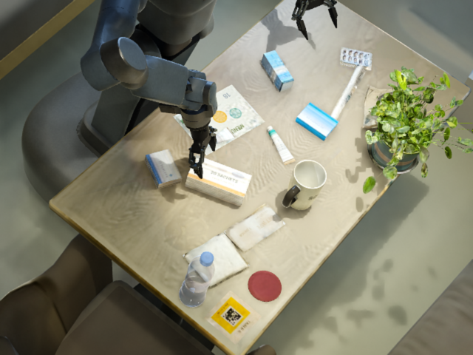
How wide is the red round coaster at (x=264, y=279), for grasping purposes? 0.09 m
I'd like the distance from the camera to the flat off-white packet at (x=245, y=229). 2.92 m
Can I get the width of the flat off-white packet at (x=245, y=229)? 0.08 m
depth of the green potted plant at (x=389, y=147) 3.01 m
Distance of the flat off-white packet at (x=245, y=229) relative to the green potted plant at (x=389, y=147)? 0.46 m
